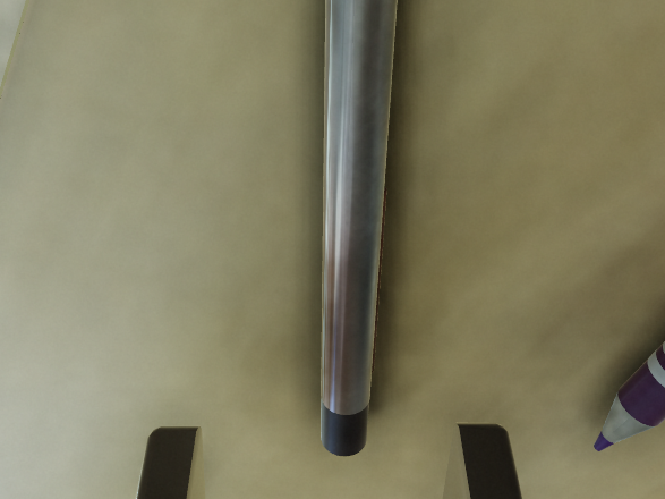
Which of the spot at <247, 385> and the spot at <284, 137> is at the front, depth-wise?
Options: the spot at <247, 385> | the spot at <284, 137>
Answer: the spot at <284, 137>
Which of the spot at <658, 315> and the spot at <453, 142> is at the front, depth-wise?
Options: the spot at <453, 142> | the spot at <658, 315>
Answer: the spot at <453, 142>
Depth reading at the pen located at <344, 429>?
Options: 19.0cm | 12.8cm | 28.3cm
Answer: 12.8cm
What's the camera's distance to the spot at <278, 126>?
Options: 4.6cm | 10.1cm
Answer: 10.1cm
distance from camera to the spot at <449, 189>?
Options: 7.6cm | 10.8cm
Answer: 10.8cm
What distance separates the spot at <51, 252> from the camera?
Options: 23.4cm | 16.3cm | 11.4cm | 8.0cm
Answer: 11.4cm
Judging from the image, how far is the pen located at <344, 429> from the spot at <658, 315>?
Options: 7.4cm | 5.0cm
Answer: 5.0cm
